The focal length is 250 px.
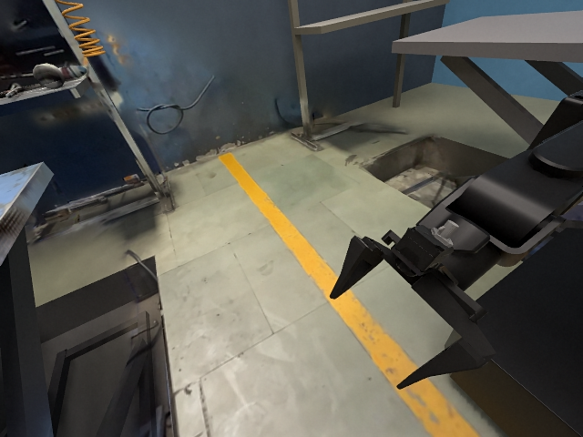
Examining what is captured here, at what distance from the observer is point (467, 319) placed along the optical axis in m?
0.198

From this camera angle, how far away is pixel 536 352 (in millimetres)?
539

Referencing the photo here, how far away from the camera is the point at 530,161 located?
0.232 meters

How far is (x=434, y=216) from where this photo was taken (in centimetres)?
23.7

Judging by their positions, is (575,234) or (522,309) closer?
(522,309)

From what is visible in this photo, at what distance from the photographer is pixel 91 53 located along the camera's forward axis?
3.716 ft

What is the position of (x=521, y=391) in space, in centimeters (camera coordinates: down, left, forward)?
(34.9, -46.4, 50.6)

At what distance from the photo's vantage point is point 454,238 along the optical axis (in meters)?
0.217

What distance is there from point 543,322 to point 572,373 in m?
0.107

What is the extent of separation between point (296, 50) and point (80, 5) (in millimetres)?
1191

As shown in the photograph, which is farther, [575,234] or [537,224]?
[575,234]

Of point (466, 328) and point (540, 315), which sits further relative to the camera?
point (540, 315)

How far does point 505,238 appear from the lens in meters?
0.213

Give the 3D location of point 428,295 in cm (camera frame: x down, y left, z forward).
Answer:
(6.6, -11.8, 21.5)

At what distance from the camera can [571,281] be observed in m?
0.643

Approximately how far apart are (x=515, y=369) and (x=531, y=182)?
20.83 inches

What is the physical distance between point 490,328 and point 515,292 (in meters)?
0.137

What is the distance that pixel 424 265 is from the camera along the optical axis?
16.4cm

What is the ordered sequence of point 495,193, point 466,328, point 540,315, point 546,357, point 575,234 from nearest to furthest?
1. point 466,328
2. point 495,193
3. point 546,357
4. point 540,315
5. point 575,234

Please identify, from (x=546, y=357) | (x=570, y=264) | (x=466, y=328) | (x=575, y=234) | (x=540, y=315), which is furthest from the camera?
(x=575, y=234)

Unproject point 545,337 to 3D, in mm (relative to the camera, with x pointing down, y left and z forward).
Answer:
(265, -566, 558)

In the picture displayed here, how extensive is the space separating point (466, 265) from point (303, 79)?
6.477ft

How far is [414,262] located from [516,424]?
714 mm
